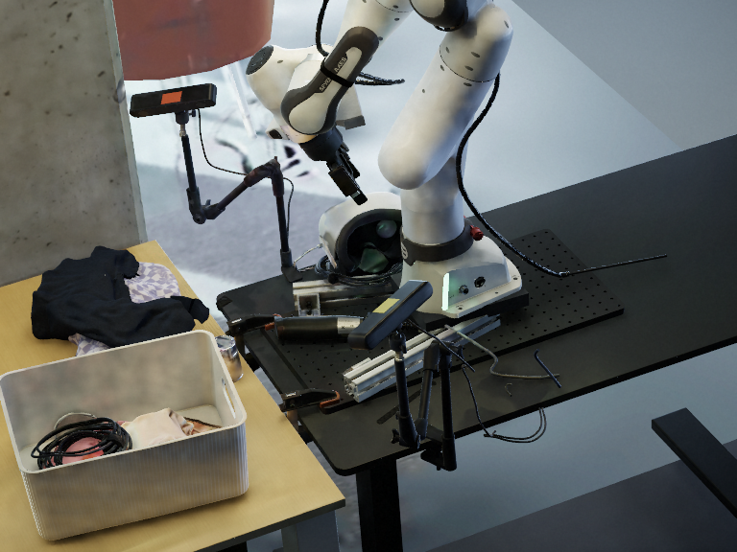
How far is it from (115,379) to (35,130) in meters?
0.578

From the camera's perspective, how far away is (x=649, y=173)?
4980mm

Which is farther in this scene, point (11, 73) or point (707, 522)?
point (707, 522)

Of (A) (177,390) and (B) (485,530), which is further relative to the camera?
(B) (485,530)

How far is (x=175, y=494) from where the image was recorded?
13.749ft

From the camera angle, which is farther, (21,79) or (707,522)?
(707,522)

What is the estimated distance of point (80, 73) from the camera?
4.664m

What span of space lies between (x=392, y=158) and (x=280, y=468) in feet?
1.854

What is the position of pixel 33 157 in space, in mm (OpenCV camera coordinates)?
(-630, -223, 4711)

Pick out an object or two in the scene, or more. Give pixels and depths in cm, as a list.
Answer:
- white basket (168, 471): 415.7 cm
- black cylinder (320, 326): 455.3 cm
- black shirt (93, 288): 461.8 cm

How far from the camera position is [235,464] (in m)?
4.191

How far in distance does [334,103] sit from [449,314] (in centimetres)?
44.7

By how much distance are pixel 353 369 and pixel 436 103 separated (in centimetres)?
51.0

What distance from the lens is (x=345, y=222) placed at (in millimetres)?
4631

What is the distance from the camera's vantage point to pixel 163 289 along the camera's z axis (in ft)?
15.398

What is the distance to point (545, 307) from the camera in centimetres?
461.0

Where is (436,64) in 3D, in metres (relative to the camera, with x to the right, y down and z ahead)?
(0.115, -0.359, 4.246)

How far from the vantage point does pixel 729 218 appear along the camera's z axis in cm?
482.8
